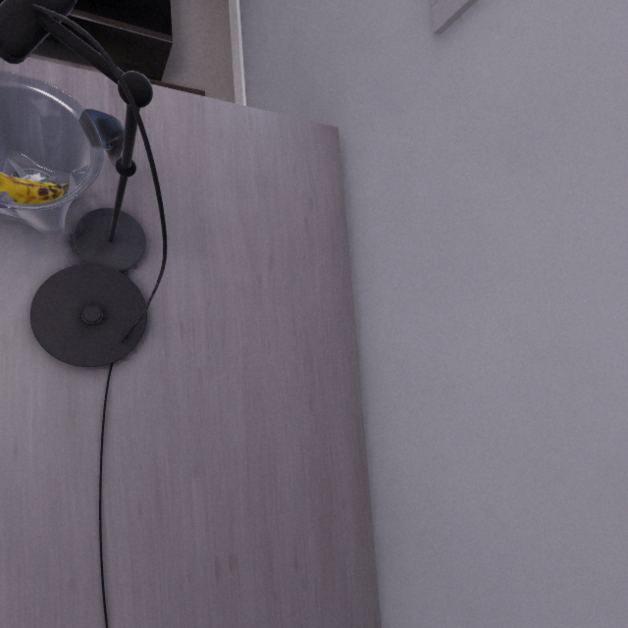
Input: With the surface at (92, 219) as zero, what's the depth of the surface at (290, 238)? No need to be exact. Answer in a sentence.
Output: The surface at (290, 238) sits 0.20 metres further back.
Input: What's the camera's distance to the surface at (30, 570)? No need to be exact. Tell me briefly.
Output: Looks like 0.66 metres.
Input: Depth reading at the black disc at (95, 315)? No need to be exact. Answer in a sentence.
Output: The black disc at (95, 315) sits about 0.70 metres away.
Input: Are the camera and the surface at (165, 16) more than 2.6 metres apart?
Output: no
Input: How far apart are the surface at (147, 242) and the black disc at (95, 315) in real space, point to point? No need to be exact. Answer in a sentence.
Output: It's about 0.17 metres.
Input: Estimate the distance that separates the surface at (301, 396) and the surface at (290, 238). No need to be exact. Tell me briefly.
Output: Around 0.35 metres.
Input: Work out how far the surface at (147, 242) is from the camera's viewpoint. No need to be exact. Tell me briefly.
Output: Depth: 0.79 metres.
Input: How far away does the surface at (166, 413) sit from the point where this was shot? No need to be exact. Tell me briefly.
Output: About 0.77 metres from the camera.
